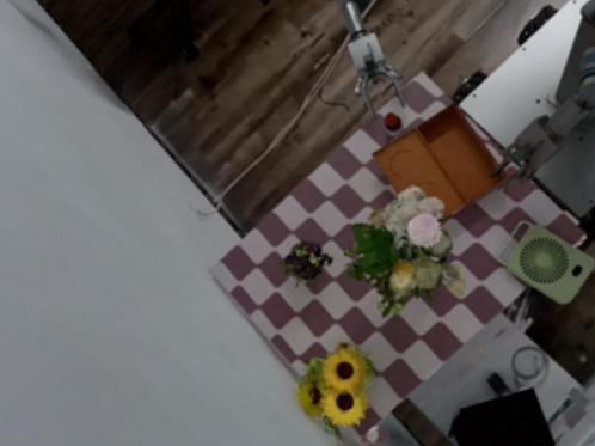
**Question:** Estimate the distance from the camera to the black box near [495, 429].
**Answer:** 1.6 m

**Question:** Distance of the green portable fan near [554, 264] from camera < 2.2 m? Reply YES or NO.
**Answer:** YES

**Question:** Which one's nearer, point [492, 101] or point [434, 266]?
**Answer:** Point [434, 266]

